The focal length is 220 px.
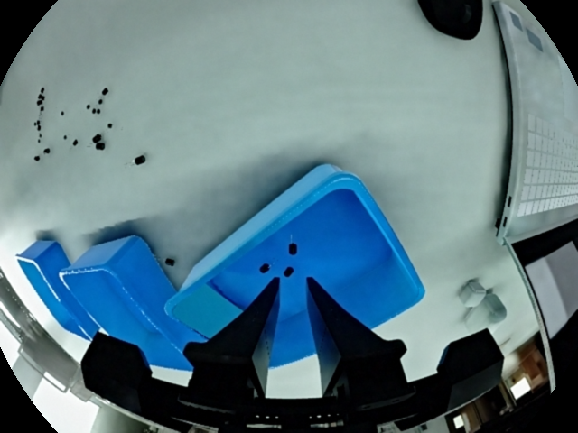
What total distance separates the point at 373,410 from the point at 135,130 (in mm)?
226

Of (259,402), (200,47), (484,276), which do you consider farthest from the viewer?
(484,276)

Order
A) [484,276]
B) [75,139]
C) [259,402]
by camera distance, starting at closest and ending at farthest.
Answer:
[259,402] → [75,139] → [484,276]

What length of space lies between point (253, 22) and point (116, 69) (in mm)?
116

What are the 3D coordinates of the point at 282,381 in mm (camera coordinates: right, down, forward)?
(-12, 295, 314)

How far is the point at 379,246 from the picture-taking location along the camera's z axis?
0.176 meters

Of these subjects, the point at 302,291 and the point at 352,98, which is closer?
the point at 352,98

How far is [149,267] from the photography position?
0.564 ft

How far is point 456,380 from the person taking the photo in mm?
46

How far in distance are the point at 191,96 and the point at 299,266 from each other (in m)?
0.159

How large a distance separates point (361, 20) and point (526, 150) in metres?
0.187

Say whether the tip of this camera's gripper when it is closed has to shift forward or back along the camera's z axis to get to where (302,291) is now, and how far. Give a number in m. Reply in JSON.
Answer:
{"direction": "forward", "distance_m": 0.059}

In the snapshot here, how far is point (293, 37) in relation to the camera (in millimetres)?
108

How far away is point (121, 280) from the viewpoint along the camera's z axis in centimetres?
13.0

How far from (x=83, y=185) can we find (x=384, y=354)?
0.272 meters

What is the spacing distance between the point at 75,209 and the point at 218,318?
20.4 cm

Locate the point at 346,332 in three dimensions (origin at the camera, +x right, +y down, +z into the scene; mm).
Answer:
(23, 47, 78)

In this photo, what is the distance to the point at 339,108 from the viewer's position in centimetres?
13.0

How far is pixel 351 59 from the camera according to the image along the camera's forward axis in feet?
0.374

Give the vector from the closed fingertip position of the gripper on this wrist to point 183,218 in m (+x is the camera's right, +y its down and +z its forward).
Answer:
(-0.090, -0.040, 0.027)

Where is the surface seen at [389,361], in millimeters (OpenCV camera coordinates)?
(40, 58, 68)

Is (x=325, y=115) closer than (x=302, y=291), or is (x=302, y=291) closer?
(x=325, y=115)

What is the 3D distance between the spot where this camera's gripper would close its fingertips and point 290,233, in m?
0.042

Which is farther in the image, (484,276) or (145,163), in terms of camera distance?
(484,276)

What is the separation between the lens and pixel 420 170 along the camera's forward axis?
148mm

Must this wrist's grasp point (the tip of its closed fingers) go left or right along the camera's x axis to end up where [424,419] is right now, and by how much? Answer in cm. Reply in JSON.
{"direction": "right", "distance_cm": 5.4}

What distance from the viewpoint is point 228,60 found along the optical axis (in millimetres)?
114
